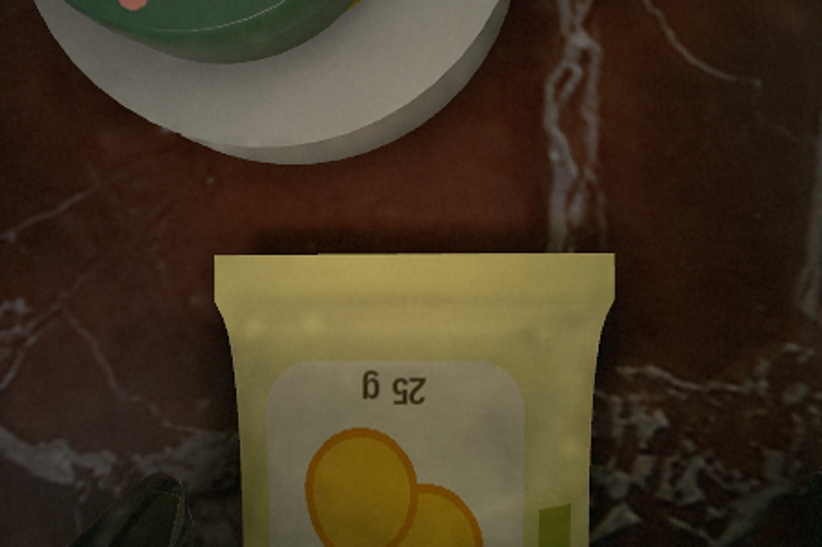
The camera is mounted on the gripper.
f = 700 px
Operator: What direction, left or right, puts the gripper in line with the surface at [207, 424]?
Robot: left
Operator: What's the approach distance from the fingertips to the surface at [207, 424] (inches)?
Robot: 0.5
Operator: How far do I need to slide sideways to line up with the surface at [560, 24] (inches)?
Robot: 0.4 right
Operator: Left of the end effector or right of it, where's the surface at [209, 281]?
Robot: left
